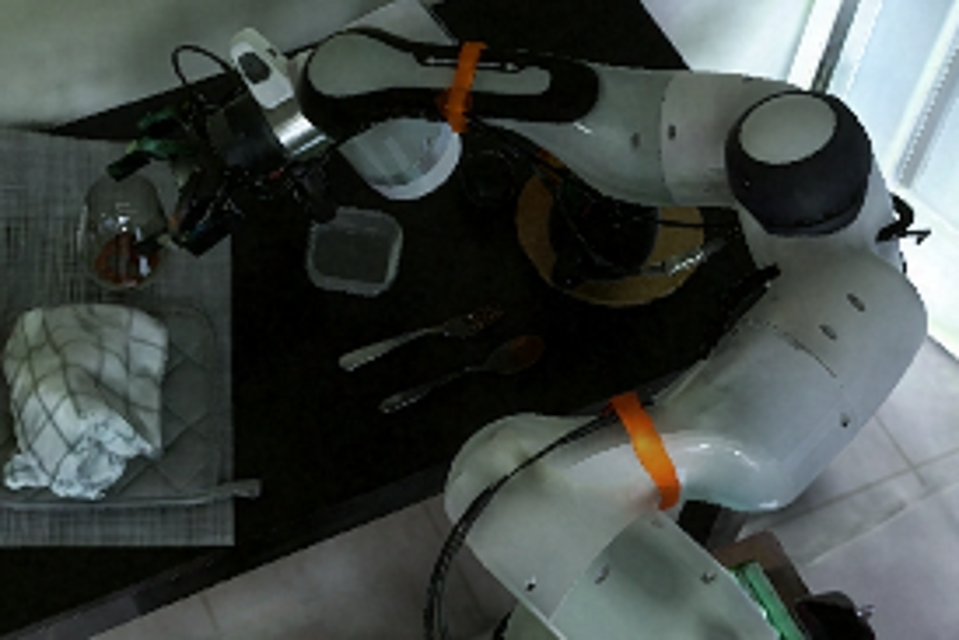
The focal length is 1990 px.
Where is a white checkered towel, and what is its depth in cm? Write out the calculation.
Position in the image: (89, 442)
Edges: (85, 304), (85, 496)
Size in pixels = 496 - 304 = 192 px
Physical size: about 18.0 cm
Distance from the camera = focal length * physical size / size in pixels = 1990 * 18.0 / 192 = 186.6 cm
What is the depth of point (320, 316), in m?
1.898
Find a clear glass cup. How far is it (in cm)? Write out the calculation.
Position in the image: (106, 246)
Edges: (124, 171), (124, 289)
Size in pixels = 289 - 171 = 118 px
Physical size: about 11.1 cm
Distance from the camera = focal length * physical size / size in pixels = 1990 * 11.1 / 118 = 187.2 cm
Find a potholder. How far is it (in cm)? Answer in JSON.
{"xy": [183, 421], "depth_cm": 181.0}
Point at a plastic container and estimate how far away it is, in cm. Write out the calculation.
Position in the image: (351, 253)
Edges: (308, 242), (398, 257)
Size in pixels = sqrt((398 - 308)^2 + (257 - 242)^2) = 91 px
Physical size: about 9.2 cm
Distance from the camera = focal length * physical size / size in pixels = 1990 * 9.2 / 91 = 201.2 cm
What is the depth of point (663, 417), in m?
1.348
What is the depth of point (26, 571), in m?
1.725
